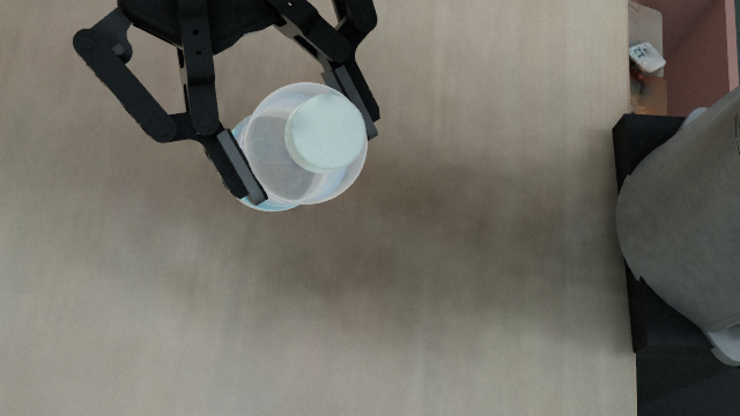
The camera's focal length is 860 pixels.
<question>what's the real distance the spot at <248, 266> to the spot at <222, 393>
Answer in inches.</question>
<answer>3.4</answer>
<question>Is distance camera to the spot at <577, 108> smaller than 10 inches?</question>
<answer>no</answer>
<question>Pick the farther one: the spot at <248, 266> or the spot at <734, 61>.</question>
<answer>spot at <734, 61></answer>
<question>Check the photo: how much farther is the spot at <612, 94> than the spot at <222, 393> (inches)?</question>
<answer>4.2</answer>
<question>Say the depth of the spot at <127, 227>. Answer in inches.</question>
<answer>23.0</answer>
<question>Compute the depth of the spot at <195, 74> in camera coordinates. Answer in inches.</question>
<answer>14.7</answer>
